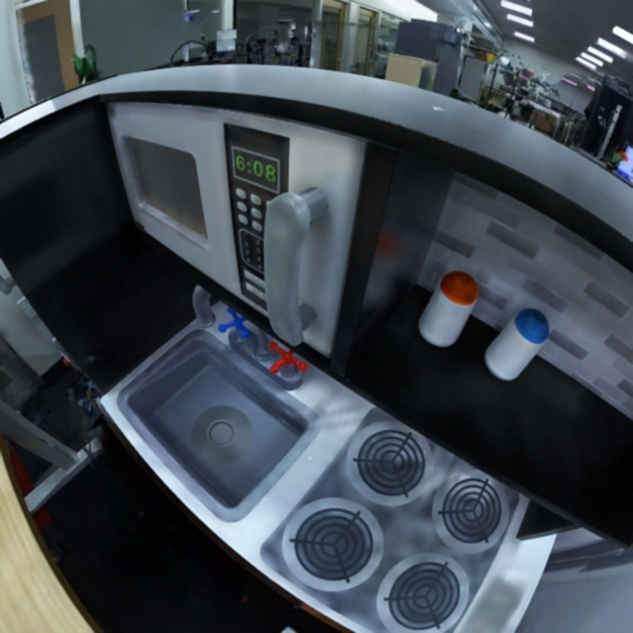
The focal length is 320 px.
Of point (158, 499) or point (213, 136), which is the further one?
point (158, 499)

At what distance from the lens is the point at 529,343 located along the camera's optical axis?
18.5 cm

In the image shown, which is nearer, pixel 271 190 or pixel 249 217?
pixel 271 190

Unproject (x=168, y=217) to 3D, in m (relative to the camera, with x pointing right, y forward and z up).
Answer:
(-0.139, 0.268, 0.094)

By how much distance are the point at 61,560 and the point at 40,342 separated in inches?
38.41

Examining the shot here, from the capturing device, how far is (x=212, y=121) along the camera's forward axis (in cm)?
14.9

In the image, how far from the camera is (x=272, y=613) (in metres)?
0.759

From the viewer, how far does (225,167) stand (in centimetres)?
16.7

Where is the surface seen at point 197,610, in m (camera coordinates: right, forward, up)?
(-0.422, 0.728, -1.042)

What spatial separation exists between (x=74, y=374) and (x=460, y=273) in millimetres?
1756

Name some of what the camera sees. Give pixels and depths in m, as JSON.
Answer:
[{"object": "toy shaker", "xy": [521, 335], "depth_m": 0.188}]

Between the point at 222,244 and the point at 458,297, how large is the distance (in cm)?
17.0

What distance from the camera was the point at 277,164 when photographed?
142 mm

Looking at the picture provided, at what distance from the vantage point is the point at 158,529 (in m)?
0.913

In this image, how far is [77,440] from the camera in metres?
1.079

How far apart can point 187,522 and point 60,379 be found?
3.285 feet

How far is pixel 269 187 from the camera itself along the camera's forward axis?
15.5 centimetres

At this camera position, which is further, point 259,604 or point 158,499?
point 158,499
